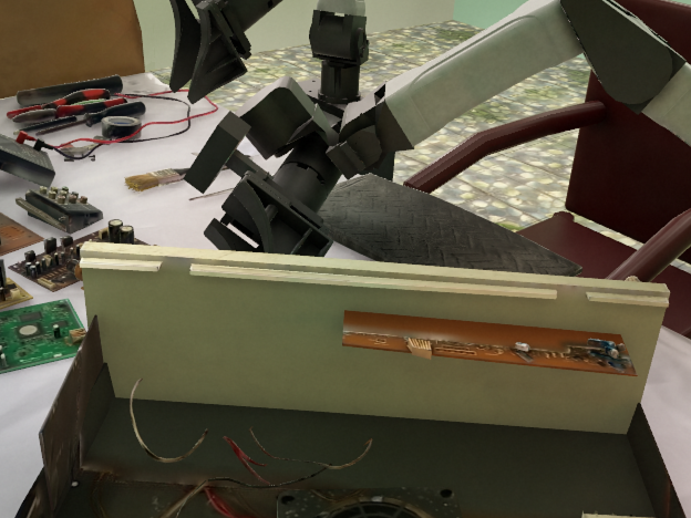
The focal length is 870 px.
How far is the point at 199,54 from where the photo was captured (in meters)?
1.055

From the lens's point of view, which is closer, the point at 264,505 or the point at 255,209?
the point at 264,505

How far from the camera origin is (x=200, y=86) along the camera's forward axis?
1076mm

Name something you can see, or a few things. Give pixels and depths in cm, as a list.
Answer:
- red handled pliers [49, 112]: 129.0 cm
- black rca jack block [49, 204]: 99.5 cm
- black multimeter [7, 151]: 106.1 cm

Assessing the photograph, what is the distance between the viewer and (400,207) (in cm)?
106.9

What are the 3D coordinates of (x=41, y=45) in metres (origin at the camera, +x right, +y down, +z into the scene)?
(-0.480, -0.337, 1.380)

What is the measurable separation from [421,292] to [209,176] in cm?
28.4

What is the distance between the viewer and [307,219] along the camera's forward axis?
825mm

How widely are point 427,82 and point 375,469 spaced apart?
1.193ft

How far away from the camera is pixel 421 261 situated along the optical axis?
958 mm

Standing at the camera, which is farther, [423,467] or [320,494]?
[423,467]

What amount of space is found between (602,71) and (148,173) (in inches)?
23.40

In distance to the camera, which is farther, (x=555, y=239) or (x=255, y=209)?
(x=555, y=239)

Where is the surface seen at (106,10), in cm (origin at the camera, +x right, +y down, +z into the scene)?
(-39.5, -41.2, 144.8)

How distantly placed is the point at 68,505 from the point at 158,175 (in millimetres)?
578

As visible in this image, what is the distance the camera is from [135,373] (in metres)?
0.713

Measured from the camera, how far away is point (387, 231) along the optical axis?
1.007m

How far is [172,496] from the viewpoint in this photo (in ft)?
2.066
